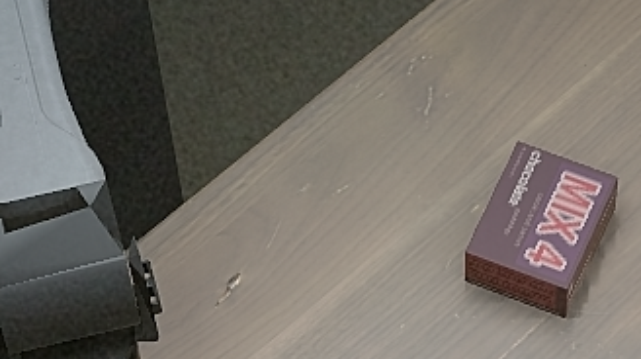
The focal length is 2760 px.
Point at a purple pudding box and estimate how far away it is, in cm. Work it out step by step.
Location: (557, 244)
Opposite edges: (509, 298), (572, 160)
Span in pixels = √((572 - 509)² + (298 - 160)²) = 152 px
Physical span ≈ 9.3 cm
Depth = focal length · physical span / span in pixels = 2760 · 9.3 / 152 = 168.9 cm
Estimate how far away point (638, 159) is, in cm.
172.9
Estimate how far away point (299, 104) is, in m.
2.76
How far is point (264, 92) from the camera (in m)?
2.76
